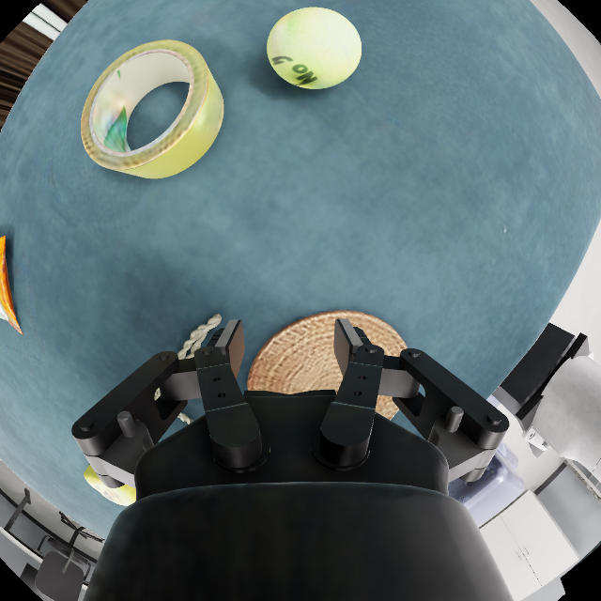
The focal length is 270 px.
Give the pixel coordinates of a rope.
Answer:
(213,321)

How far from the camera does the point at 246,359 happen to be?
0.753 ft

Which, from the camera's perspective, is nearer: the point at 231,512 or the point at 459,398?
the point at 231,512

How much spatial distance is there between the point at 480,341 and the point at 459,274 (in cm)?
8.3

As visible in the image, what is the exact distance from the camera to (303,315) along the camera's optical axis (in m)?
0.221

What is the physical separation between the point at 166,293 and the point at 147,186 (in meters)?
0.091

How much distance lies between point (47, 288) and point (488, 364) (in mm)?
488

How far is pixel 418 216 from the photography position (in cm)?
20.3

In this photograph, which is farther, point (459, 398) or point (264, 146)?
point (264, 146)

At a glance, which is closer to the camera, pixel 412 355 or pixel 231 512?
pixel 231 512

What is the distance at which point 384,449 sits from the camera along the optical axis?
6.1 centimetres

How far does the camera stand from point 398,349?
230 millimetres

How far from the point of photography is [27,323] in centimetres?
20.6

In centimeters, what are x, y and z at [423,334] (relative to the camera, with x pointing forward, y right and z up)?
(23.3, 11.3, -3.2)

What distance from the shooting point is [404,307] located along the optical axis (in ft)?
0.736

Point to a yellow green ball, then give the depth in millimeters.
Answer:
[321, 38], 107 millimeters

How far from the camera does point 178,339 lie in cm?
22.1

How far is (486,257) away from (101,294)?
1.189 ft

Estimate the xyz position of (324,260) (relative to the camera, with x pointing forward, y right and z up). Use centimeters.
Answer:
(20.9, 1.9, 3.1)
